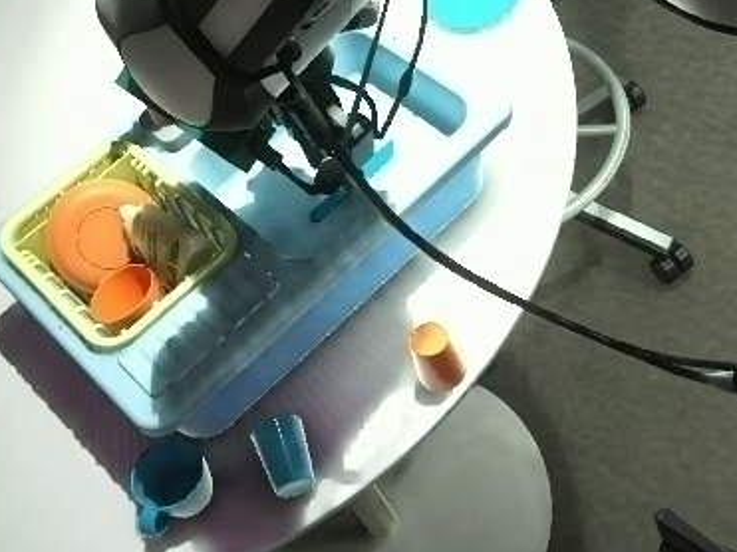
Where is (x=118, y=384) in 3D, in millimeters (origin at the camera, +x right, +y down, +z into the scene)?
(-185, 81, 839)

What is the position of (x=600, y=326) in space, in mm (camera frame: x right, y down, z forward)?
(445, 97, 2073)

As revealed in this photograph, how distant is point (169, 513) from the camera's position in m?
0.847

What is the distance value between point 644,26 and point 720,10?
2257 millimetres

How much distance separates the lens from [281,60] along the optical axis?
0.599m

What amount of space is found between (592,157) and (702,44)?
37.7 cm

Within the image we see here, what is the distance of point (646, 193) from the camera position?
7.247 feet

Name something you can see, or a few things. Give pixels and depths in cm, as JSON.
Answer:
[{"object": "blue mug", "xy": [155, 481], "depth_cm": 88.2}, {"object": "blue toy sink", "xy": [259, 213], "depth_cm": 97.1}, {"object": "orange cup", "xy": [430, 364], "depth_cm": 84.0}, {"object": "yellow dish rack", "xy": [24, 221], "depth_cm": 95.0}, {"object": "blue cup", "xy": [281, 451], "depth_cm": 84.2}]

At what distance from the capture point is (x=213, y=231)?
2.926 ft

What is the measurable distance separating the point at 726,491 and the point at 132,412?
4.306ft

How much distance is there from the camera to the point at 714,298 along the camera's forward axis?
2.040 metres

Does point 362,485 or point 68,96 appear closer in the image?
point 362,485

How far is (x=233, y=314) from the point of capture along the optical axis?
0.842m

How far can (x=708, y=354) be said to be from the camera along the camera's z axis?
1982 mm

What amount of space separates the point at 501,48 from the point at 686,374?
0.583 meters

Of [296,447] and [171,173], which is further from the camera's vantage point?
[171,173]

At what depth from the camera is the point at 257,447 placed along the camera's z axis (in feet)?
2.816

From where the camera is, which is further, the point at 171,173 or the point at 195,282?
the point at 171,173
